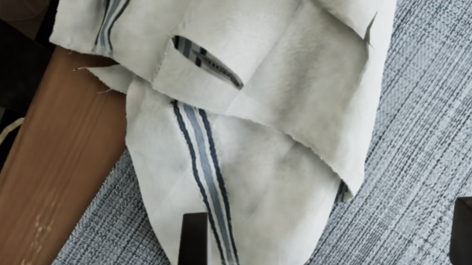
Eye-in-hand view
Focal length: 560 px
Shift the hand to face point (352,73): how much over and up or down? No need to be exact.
Aiming the tool tip at point (352,73) without moving forward requires 4 centimeters to the right and 2 centimeters up.

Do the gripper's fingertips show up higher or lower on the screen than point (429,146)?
In the image, the gripper's fingertips appear lower than point (429,146).

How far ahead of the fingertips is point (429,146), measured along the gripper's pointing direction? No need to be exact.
Looking down the gripper's axis, the fingertips are behind point (429,146) by 19 centimeters.

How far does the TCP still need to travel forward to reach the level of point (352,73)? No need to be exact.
The forward offset of point (352,73) from the gripper's fingertips along the approach axis is 14 centimeters.

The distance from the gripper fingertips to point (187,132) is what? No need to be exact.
Point (187,132) lies roughly 16 centimeters from the fingertips.

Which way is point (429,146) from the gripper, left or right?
To bring the tool in line with point (429,146), nudge it right.

